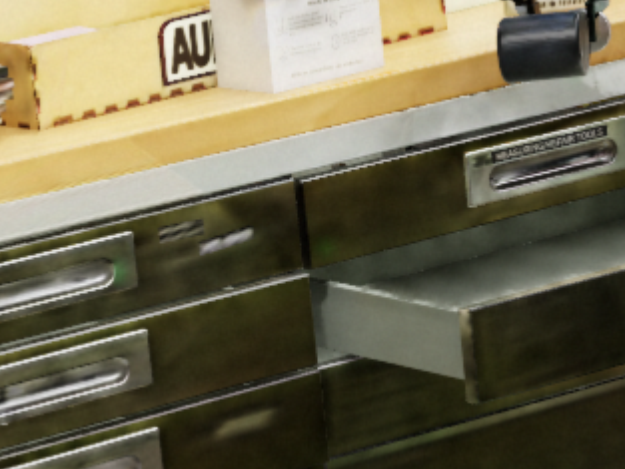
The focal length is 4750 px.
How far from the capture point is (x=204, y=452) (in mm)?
4280

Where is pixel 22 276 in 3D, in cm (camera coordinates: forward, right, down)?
(415.2, -25.3, 3.7)

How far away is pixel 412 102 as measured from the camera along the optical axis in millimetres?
4386

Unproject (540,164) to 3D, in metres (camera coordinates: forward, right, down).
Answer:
(4.489, 0.215, -0.066)

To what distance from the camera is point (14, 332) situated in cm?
416.0

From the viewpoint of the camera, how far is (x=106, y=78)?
429.8 centimetres

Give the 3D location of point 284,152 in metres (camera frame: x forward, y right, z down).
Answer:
(4.308, -0.025, -0.074)

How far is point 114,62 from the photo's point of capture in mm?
4302

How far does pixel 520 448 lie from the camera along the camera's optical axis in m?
4.511

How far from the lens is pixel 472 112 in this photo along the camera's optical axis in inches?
174.29

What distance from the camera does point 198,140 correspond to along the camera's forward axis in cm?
425.2

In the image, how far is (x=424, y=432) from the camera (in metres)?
4.442
